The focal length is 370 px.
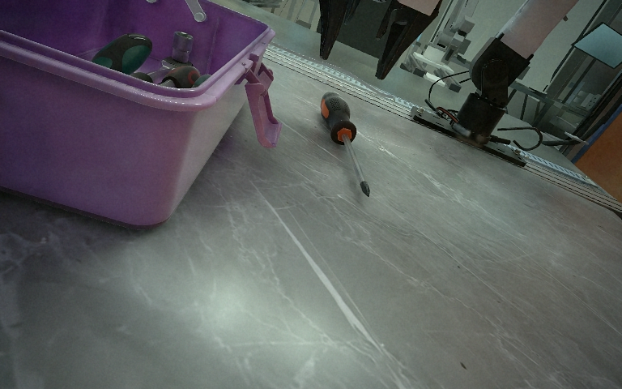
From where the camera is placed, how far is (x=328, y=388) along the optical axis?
14.1cm

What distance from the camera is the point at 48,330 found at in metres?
0.122

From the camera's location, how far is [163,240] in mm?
174

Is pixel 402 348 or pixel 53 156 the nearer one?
pixel 53 156

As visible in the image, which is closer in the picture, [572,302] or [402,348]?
[402,348]

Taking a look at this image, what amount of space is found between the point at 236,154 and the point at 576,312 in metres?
0.270

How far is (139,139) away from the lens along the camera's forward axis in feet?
0.474

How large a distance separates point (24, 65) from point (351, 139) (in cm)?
27.7

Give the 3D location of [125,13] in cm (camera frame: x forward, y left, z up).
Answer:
(35.4, 17.8, 17.4)

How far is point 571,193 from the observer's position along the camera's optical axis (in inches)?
23.22

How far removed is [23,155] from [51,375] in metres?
0.089

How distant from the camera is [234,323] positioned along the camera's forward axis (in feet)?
0.490

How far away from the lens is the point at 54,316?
12.6 cm

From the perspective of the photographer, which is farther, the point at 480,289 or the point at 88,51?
the point at 88,51

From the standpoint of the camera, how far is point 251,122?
33.6 cm

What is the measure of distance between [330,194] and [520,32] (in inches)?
17.56

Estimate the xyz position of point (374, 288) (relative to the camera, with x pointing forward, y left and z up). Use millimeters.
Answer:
(200, -35, -51)

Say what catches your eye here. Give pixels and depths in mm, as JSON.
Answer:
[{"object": "small silver socket", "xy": [181, 54], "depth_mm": 341}, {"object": "black screwdriver", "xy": [340, 126], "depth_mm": 358}]
